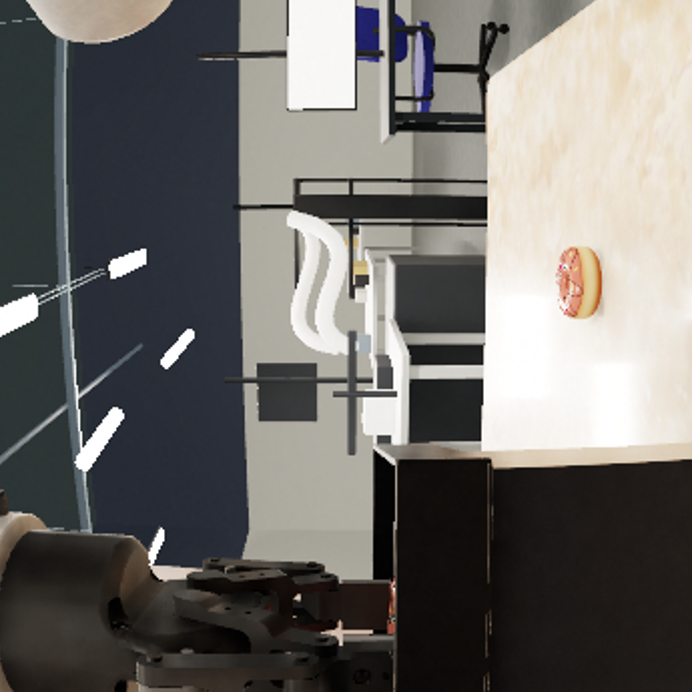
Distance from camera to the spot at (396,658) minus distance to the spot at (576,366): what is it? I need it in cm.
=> around -37.4 cm
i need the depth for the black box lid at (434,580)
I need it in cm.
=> around 21.1 cm
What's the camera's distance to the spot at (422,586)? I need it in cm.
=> around 21.1 cm
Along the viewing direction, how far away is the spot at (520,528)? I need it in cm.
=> around 21.6 cm
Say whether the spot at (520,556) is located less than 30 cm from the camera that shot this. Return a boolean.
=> true
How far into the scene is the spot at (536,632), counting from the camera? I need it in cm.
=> around 21.3 cm
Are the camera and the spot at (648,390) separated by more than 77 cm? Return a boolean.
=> false
